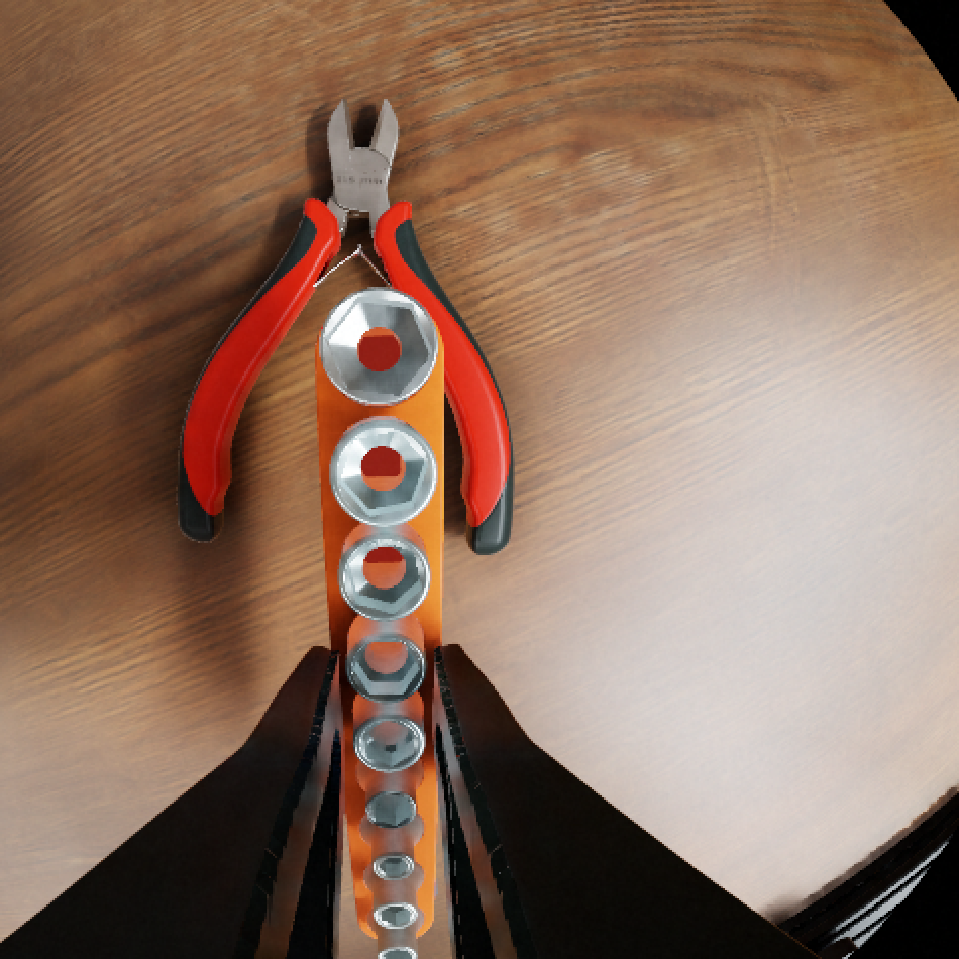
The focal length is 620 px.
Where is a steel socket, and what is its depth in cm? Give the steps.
Pixel: (408, 501)
Edge pixels: (353, 517), (413, 428)
Span in pixels = sqrt((413 - 353)**2 + (517 - 428)**2) = 107 px
Real span ~ 1.4 cm
Distance from the camera = focal length * real span / span in pixels = 620 * 1.4 / 107 = 8.1 cm
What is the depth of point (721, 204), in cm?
13.9
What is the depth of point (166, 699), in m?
0.158
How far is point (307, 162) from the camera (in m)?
0.133
